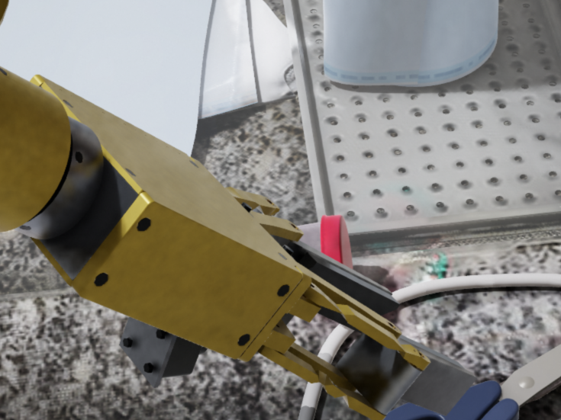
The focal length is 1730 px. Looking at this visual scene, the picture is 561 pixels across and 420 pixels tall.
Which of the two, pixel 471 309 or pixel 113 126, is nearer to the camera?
pixel 113 126

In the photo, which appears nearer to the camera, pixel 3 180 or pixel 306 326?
pixel 3 180

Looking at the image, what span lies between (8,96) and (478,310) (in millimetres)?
438

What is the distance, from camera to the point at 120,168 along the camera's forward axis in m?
0.566

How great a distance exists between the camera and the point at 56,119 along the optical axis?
1.804ft

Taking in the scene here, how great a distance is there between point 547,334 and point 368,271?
10.4cm

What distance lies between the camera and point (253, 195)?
2.366ft

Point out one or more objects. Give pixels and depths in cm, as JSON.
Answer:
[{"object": "white power cord", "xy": [484, 282], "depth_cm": 92.4}]

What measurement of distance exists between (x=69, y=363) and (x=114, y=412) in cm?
4.3

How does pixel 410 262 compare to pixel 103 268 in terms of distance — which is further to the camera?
pixel 410 262

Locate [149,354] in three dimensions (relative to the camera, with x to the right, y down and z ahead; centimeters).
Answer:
(-4.9, 5.4, 65.3)

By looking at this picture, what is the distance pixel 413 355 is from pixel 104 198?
0.510 feet

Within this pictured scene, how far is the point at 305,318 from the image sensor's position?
63.6 cm

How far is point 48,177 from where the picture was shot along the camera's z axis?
0.545m

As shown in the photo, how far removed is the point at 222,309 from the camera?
60.3 cm

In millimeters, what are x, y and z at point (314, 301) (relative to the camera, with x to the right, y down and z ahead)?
(12, 34, 635)

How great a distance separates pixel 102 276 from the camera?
1.837 feet

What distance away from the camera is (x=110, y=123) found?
0.616 m
